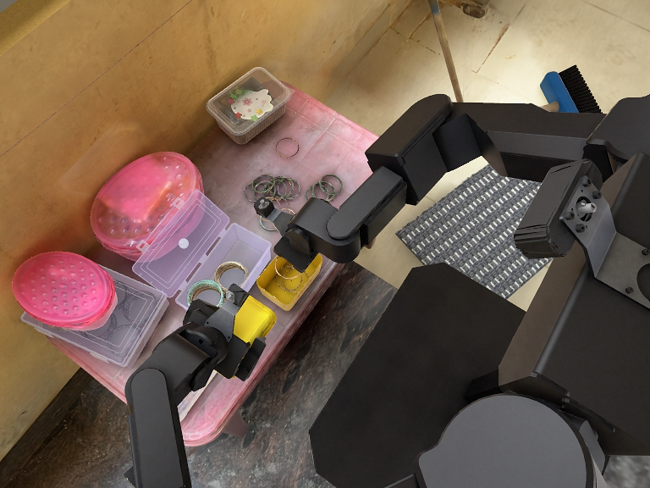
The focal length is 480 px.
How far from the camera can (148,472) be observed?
527 millimetres

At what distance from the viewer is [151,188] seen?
96.9 centimetres

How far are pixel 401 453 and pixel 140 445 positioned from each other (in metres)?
0.71

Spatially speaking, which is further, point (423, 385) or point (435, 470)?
point (423, 385)

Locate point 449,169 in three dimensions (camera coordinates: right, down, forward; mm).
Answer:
(212, -127, 819)

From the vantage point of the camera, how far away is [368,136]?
3.865ft

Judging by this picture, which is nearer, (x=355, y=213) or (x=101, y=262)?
(x=355, y=213)

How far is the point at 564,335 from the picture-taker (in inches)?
15.64

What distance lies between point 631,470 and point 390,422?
0.74 meters

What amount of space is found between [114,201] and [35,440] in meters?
0.76

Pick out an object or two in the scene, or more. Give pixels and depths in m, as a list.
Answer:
- wooden stick [436, 11]: 1.376 m
- open translucent box [166, 273]: 0.925 m
- clear plastic box [249, 132]: 1.125 m

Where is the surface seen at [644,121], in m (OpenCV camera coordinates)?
(0.349, -0.134, 0.527)

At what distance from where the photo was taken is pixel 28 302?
32.93 inches

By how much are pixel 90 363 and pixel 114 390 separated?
0.239 ft

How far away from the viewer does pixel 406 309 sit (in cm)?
122.5

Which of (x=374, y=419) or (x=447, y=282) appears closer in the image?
(x=374, y=419)

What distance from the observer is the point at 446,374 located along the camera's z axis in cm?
116.5

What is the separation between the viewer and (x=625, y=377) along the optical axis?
1.265 feet
